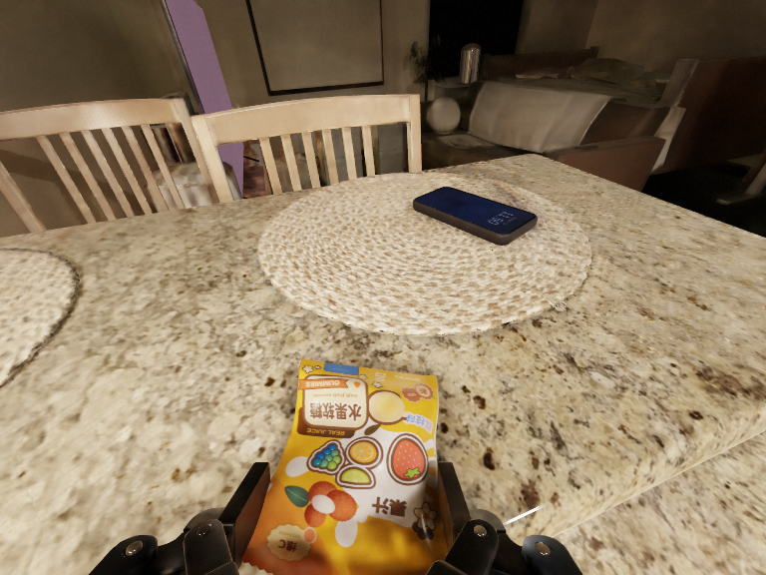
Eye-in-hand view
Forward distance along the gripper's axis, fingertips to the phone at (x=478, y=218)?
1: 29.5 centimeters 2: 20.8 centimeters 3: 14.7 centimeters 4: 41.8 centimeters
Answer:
2
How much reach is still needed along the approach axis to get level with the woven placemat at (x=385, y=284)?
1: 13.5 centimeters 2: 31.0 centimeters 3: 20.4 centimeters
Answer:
1
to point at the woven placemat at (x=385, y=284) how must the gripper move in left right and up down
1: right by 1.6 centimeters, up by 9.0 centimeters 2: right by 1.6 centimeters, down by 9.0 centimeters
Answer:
1
